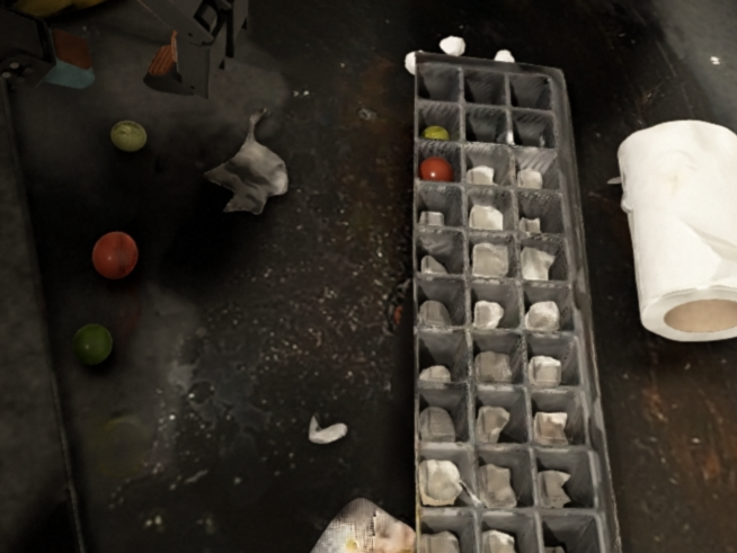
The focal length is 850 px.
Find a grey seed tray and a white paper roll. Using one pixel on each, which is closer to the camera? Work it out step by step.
Grey seed tray: at (485, 96), depth ≈ 50.0 cm
White paper roll: at (678, 202), depth ≈ 43.2 cm
Depths: 43.2 < 50.0
Answer: white paper roll
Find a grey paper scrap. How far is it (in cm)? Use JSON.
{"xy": [247, 177], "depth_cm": 46.8}
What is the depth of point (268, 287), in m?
0.442
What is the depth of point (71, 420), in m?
0.395
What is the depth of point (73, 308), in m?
0.423
